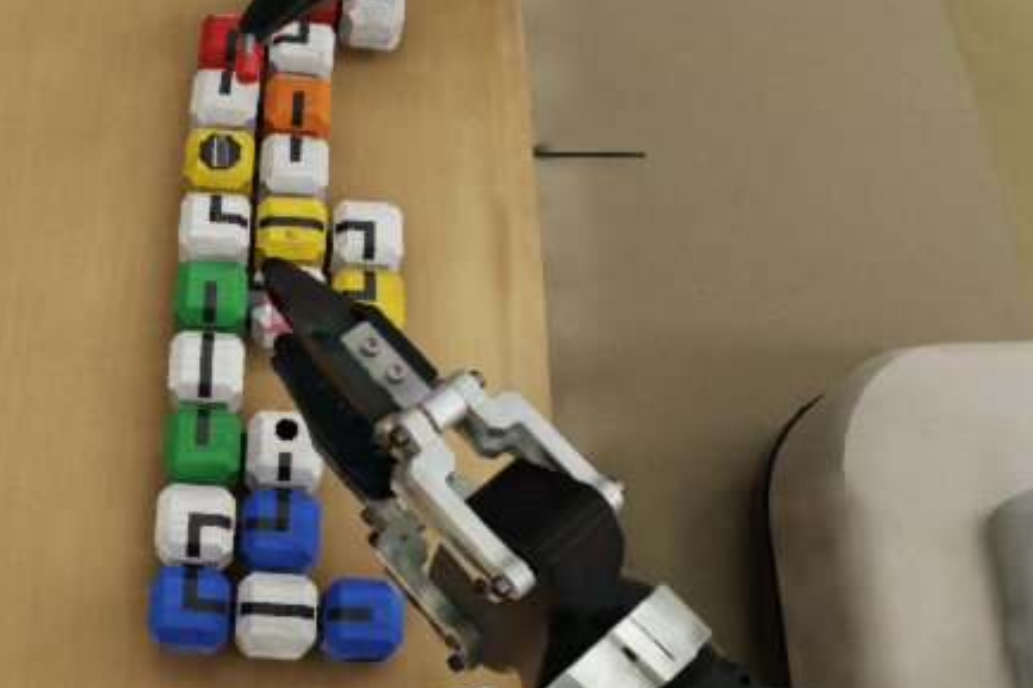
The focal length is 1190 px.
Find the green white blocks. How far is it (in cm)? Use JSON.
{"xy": [208, 363], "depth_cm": 45.7}
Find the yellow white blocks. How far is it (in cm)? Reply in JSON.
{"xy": [365, 232], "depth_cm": 49.1}
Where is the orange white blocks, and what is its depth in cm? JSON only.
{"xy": [291, 144], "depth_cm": 50.7}
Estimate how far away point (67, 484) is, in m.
0.457
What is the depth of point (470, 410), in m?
0.295
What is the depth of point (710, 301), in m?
1.387
